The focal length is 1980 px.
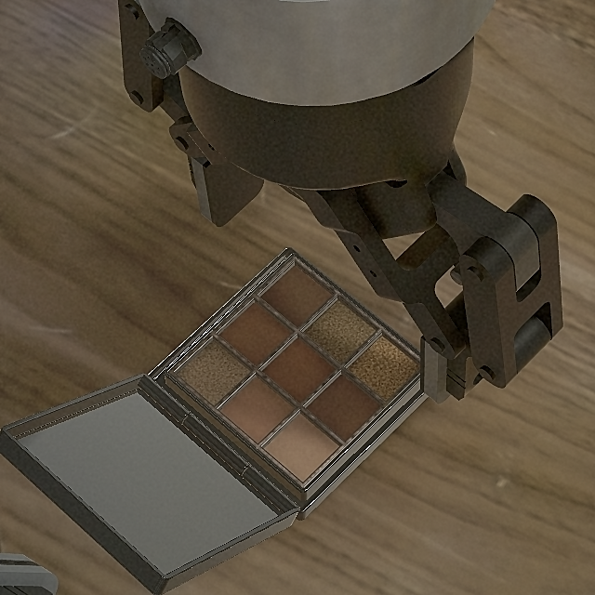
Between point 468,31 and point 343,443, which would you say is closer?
point 468,31

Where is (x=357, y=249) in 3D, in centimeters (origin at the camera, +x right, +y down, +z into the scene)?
(1.6, -1.3, 53.2)

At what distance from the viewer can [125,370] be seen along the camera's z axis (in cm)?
62.7

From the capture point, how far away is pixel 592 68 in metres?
0.679

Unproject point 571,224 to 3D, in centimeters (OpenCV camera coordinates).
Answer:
(9.0, -2.4, 64.9)

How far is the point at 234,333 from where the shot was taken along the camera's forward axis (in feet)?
2.051

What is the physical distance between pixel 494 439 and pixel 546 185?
0.095 meters

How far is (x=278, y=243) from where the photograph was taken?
0.649m

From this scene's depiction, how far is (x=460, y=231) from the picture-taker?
19.96 inches

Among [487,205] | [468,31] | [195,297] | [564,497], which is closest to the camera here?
[468,31]

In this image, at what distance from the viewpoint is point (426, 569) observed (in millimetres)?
591

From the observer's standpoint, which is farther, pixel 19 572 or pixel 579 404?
pixel 579 404

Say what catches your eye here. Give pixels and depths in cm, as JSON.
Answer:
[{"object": "eyeshadow palette", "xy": [207, 477], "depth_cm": 59.7}]

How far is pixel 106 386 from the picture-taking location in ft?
2.049

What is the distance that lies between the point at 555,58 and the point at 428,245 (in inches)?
6.49

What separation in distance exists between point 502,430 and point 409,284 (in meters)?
0.097

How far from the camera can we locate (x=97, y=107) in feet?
2.223
